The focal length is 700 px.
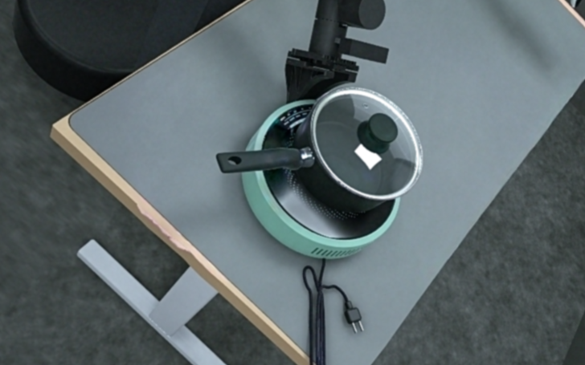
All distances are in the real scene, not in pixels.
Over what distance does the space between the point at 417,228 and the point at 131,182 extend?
512 millimetres

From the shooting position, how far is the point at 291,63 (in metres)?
1.181

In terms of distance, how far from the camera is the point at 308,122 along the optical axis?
105.8 cm

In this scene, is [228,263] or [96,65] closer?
[228,263]

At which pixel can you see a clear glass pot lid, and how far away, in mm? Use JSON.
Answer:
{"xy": [369, 139], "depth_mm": 1050}

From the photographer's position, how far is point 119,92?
113.3cm

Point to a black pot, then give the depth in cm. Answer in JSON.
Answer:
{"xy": [302, 154], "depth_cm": 103.9}

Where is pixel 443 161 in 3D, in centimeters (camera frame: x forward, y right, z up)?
(135.5, 29.5, 4.1)

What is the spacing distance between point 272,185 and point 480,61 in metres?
0.686

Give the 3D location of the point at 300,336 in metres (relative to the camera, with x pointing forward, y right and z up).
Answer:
(1.075, 0.012, -0.239)

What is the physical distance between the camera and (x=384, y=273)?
118.8 cm

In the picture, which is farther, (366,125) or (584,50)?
(584,50)

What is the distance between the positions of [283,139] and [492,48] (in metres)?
0.678

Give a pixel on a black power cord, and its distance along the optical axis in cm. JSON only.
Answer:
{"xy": [321, 338], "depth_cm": 106.7}

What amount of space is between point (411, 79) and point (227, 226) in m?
0.542

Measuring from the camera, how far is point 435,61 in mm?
1470

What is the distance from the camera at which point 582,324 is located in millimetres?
2337

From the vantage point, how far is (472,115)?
4.739 feet

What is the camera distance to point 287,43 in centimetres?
132.1

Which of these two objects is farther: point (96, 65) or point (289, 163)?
point (96, 65)
